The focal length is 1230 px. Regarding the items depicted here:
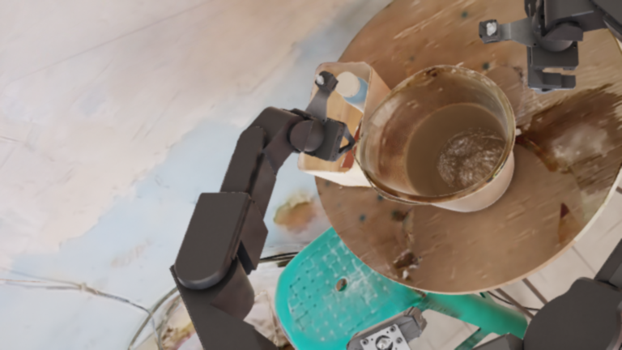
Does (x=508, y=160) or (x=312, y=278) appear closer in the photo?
(x=508, y=160)

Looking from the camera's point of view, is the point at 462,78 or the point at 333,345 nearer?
the point at 462,78

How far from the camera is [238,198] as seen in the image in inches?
70.77

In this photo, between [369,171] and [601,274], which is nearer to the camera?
[601,274]

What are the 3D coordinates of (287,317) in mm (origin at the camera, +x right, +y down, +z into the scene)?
(-48, 295, 2529)

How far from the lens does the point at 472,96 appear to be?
203.9 centimetres

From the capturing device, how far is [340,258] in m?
2.516

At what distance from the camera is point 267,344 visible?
164.4 cm

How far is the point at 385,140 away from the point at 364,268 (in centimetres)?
47.6

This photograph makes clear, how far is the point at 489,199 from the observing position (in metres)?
2.042

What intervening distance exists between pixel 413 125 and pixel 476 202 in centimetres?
18.0

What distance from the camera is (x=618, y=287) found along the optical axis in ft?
4.541

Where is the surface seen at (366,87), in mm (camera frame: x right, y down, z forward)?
(96, -151, 2129)

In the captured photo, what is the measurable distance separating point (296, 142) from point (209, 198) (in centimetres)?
20.4

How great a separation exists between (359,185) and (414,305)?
35.9 centimetres

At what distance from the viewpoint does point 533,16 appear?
1730 millimetres

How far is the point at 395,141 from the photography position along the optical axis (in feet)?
6.845
